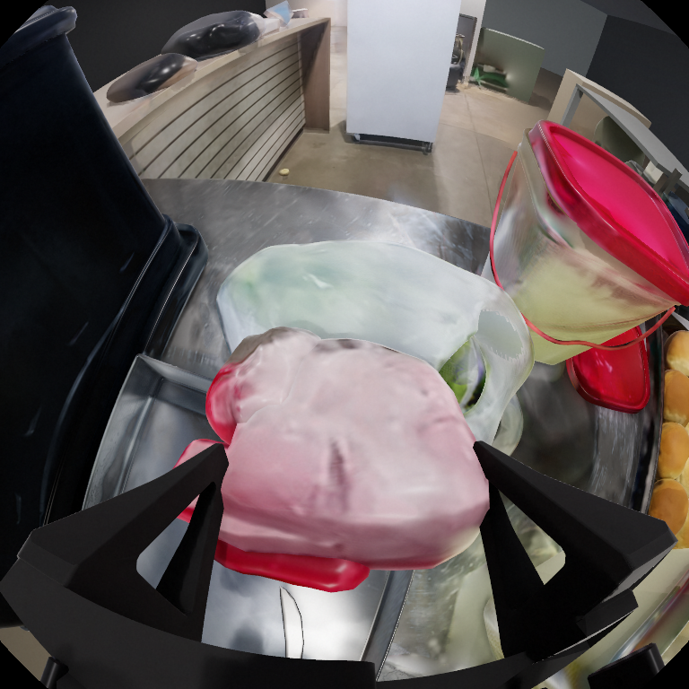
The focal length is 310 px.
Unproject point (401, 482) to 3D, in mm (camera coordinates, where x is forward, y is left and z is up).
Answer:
(90, -18, -43)

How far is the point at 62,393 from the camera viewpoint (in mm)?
203

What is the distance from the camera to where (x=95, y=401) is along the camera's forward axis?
0.240 m

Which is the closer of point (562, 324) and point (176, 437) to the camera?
point (562, 324)

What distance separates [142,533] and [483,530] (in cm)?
10.4

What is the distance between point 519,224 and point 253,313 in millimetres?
238

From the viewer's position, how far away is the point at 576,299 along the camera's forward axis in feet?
0.670

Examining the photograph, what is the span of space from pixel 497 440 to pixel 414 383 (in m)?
0.193

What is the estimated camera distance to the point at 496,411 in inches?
9.43

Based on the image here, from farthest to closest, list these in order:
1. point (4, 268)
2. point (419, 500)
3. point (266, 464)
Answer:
point (4, 268)
point (266, 464)
point (419, 500)

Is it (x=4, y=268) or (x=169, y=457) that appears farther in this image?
(x=169, y=457)

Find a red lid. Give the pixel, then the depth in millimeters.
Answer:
(572, 183), 139 millimeters

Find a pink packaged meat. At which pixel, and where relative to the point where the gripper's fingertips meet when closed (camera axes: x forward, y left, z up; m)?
[309,430], offset (0.015, 0.016, 0.007)

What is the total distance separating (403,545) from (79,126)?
366 mm

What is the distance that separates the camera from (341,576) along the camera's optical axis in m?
0.093

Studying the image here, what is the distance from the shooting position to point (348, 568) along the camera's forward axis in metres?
0.096

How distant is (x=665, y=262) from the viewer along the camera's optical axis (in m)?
0.123

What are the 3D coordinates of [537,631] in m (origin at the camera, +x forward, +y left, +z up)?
(0.046, -0.051, -0.076)

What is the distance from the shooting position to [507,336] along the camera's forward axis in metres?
0.245
